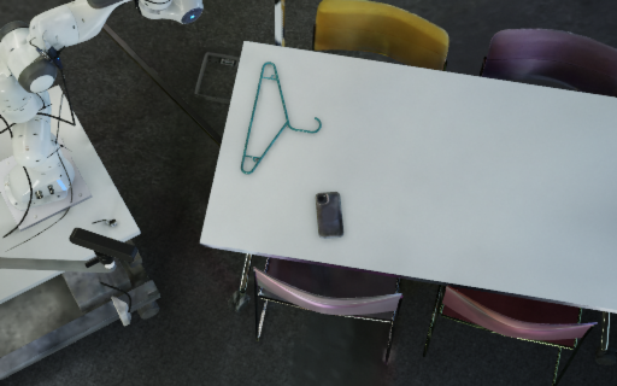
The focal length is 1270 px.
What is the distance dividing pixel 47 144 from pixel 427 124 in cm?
124.4

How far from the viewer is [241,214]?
4.032 metres

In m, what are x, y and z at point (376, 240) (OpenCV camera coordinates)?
(0.214, 0.150, 4.000)

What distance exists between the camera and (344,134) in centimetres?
415.3

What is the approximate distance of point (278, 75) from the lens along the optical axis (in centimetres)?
424.1

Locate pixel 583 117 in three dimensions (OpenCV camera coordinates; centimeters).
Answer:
(90.7, -24.8, 418.9)

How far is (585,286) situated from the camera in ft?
12.944

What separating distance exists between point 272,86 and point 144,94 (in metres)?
0.975

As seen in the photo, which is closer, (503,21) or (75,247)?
(75,247)

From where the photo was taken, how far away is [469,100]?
13.813ft

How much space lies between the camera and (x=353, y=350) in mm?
4618

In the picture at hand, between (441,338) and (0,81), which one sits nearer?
(0,81)

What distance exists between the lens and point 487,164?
4.114m

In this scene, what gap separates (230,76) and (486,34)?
1.054 metres

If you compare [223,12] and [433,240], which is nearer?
[433,240]

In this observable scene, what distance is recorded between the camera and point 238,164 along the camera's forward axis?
410.4cm

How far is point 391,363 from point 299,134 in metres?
0.980
